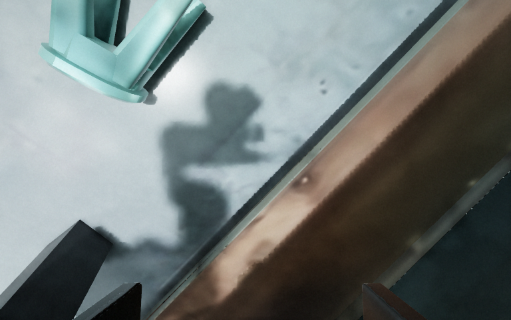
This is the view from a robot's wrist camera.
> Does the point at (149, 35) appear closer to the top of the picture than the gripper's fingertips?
Yes.
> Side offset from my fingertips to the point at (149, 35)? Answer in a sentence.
The side offset from the fingertips to the point at (149, 35) works out to 7.2 inches to the left.
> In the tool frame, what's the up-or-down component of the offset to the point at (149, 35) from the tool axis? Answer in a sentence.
The up/down move of the end effector in its own frame that lines it up with the point at (149, 35) is 12.1 inches up.
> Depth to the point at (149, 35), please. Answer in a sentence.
The point at (149, 35) has a depth from the camera of 15.8 inches.
